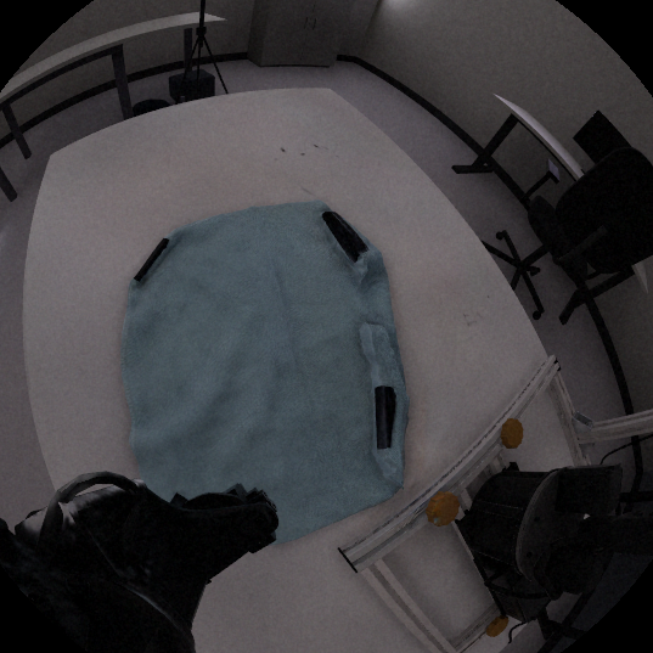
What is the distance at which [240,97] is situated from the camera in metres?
0.355

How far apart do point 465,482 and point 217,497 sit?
208 millimetres

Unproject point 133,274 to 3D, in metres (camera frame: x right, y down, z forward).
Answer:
(-0.178, -0.049, 0.209)

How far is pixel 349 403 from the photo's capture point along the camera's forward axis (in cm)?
21.1

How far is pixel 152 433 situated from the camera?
0.162 metres

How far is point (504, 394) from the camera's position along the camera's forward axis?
25.9 centimetres

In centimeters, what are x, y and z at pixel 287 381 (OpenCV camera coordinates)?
(-3.0, 4.2, 21.0)

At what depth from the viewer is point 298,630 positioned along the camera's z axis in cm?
13.0

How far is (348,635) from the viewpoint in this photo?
134 mm

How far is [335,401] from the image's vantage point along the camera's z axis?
210 millimetres

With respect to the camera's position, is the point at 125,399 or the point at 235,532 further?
the point at 125,399

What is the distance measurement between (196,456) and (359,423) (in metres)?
0.127

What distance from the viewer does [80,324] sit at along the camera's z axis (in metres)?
0.180

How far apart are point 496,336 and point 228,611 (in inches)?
15.29

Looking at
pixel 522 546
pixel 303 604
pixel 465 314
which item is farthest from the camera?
pixel 465 314

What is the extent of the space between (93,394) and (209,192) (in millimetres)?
233

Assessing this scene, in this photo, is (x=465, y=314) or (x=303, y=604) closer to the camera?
(x=303, y=604)
